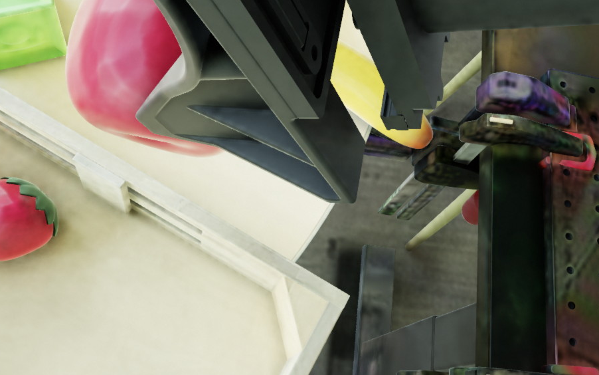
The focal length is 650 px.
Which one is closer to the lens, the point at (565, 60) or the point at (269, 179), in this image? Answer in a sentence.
The point at (269, 179) is in front.
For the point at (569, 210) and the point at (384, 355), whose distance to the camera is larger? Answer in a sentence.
The point at (384, 355) sits farther back.
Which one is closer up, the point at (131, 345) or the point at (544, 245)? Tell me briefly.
Looks like the point at (131, 345).
